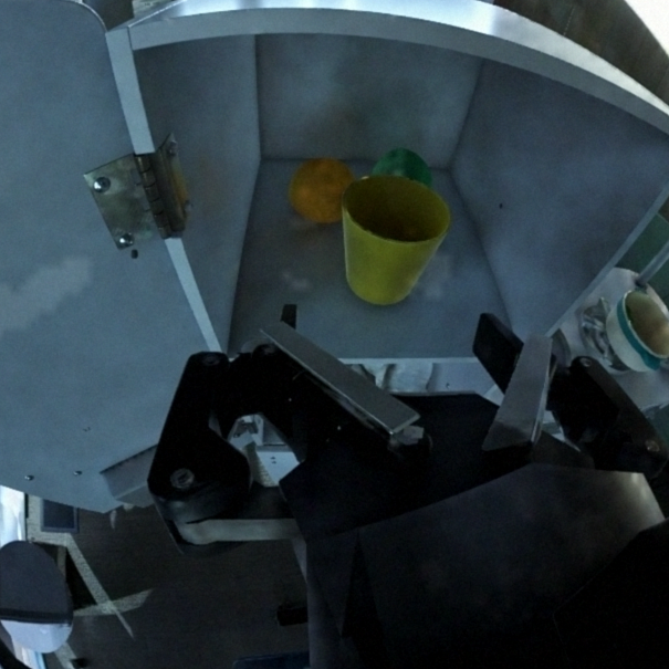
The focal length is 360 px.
For this image, determine the depth of the toy fruit at (320, 198).
Answer:
About 0.299 meters
Find the distance between the round container at (647, 349) and the camera.
Answer:
About 0.389 meters
How far would I have to move to get from the round container at (647, 349) to pixel (627, 452) in a straight line?
Answer:
About 0.486 meters
How much extra depth does pixel (493, 221) have over pixel (282, 333)?
Answer:
About 0.210 meters
Is the yellow cup at (375, 240) more than 0.44 meters from where the picture was taken? (Y/N)
Answer:
N
In this picture, how far from the camera is pixel (627, 452)?
Answer:
About 0.074 meters
What's the camera depth reading for pixel (119, 89)?
Answer:
About 0.090 meters
Report the point-to-point distance between pixel (183, 310) and the toy fruit at (320, 198).
Answer:
About 0.159 meters
